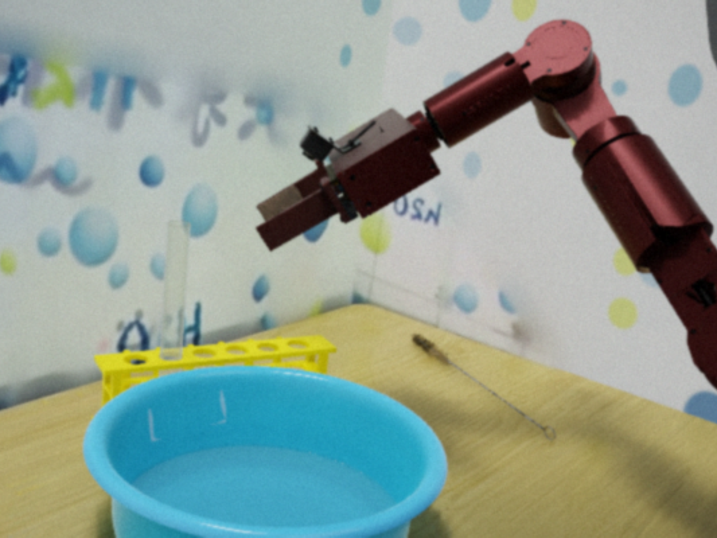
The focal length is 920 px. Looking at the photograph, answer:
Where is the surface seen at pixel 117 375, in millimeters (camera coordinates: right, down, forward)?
(-206, 92, 789)

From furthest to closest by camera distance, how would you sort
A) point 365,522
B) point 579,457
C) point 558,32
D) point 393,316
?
point 393,316 → point 579,457 → point 558,32 → point 365,522

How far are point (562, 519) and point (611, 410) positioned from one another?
0.266 m

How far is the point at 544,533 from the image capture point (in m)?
0.771

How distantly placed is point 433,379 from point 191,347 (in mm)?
322

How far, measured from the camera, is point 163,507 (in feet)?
1.916

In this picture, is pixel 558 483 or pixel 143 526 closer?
pixel 143 526

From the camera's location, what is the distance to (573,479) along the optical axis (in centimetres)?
86.8

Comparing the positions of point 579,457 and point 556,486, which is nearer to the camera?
point 556,486

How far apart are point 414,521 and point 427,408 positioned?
227mm

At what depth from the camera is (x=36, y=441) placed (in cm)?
81.9

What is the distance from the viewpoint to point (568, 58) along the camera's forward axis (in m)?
0.775

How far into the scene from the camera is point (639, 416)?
1027 mm

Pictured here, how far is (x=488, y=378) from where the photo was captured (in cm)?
108.2

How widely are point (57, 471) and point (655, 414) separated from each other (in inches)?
25.28

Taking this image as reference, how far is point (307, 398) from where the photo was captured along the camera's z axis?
2.665ft

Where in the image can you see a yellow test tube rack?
(116, 369)

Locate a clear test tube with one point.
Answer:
(170,318)

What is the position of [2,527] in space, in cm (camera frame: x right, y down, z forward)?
(-26.7, 19.4, 69.0)

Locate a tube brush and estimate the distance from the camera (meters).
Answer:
(419, 343), 1.146 meters
